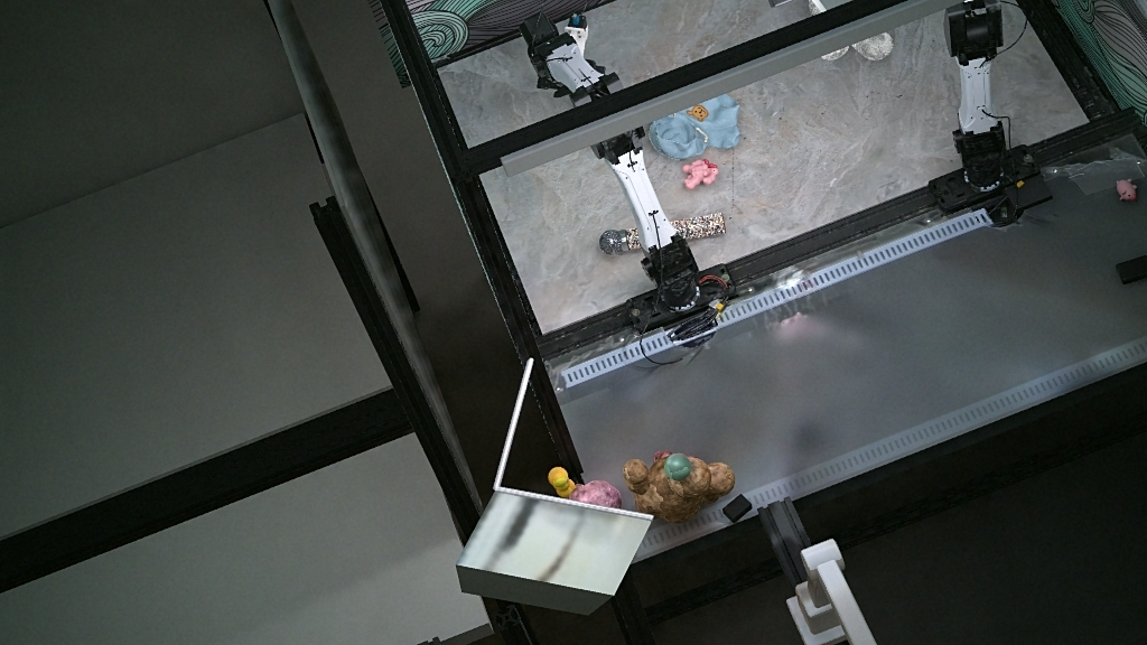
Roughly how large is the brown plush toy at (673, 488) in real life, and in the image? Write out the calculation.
Actual size ≈ 17.4 cm
Opposite edges: (634, 494), (734, 480)
Size in the image = √((734 - 634)² + (494 - 480)²) = 101 px
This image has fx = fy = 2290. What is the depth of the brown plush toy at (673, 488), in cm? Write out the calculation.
Depth = focal length · actual size / size in the image = 2290 · 17.4 / 101 = 394.5 cm
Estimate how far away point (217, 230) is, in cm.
452.5
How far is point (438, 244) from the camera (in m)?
5.36
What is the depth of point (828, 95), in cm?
443.3
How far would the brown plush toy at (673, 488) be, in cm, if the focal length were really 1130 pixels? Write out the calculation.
Depth = focal length · actual size / size in the image = 1130 · 17.4 / 101 = 194.7 cm
